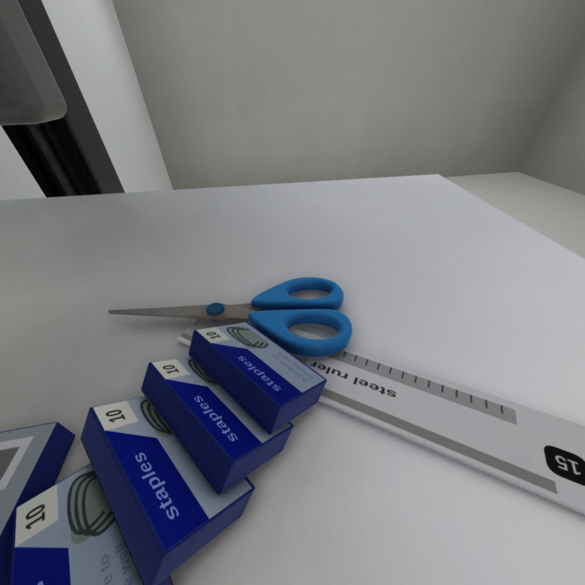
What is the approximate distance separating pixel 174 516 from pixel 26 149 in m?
0.65

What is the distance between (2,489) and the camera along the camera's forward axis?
0.261 ft

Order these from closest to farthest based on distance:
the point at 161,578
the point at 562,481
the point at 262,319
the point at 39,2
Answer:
the point at 161,578 → the point at 562,481 → the point at 262,319 → the point at 39,2

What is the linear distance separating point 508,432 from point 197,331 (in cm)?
12.6

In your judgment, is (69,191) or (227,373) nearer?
(227,373)

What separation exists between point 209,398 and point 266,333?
45 mm

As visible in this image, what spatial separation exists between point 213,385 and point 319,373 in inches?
1.85

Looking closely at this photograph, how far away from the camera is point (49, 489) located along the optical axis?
79 mm

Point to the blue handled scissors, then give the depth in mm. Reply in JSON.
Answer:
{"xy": [273, 305], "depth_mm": 147}

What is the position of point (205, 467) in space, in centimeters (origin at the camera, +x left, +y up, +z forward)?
(2.5, -5.2, 7.5)

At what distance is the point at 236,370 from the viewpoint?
9.3cm

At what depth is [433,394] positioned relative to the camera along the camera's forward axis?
0.11 meters

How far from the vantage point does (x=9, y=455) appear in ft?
0.29

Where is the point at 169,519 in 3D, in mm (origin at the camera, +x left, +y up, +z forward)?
(30, -56, 62)

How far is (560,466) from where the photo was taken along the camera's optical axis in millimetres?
86

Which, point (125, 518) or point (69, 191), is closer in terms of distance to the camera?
point (125, 518)

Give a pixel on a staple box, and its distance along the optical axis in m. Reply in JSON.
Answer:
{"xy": [225, 436], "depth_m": 0.077}

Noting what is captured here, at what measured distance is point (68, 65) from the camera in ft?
1.61

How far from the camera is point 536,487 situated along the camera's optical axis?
0.08 m
